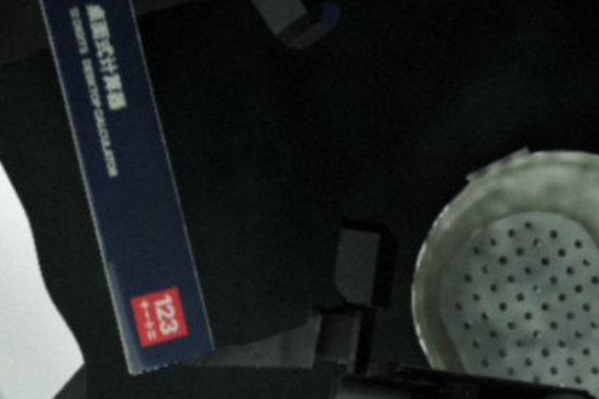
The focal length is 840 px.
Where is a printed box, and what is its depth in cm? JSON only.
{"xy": [153, 299], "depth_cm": 37.8}
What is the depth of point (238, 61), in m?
0.604
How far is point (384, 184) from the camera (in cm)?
62.5
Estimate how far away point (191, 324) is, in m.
0.381
